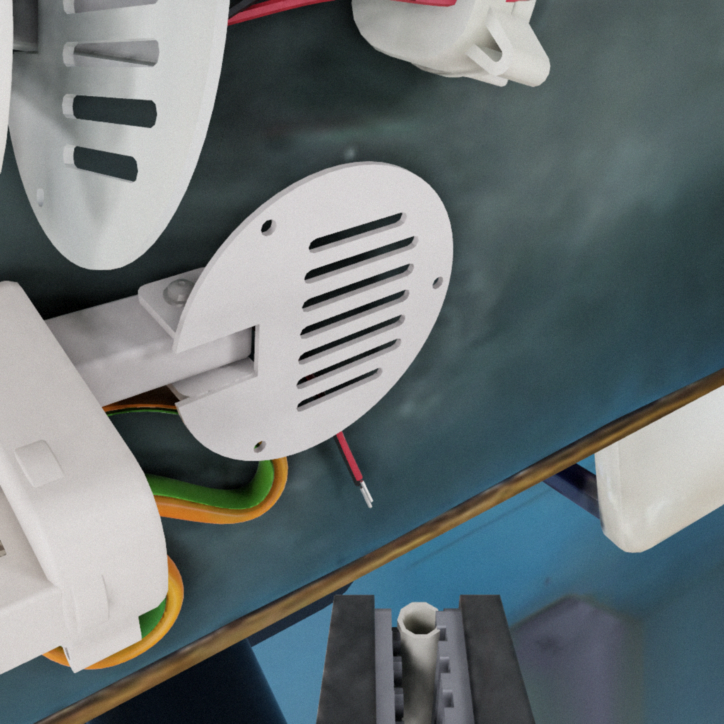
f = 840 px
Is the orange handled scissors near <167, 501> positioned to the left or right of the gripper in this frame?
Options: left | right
left
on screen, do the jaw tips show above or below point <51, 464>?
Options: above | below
below
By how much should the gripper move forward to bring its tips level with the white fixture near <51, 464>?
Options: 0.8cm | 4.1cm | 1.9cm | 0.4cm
4.1cm
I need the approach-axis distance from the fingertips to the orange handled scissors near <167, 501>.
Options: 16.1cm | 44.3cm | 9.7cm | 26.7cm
9.7cm
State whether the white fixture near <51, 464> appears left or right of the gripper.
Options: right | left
left
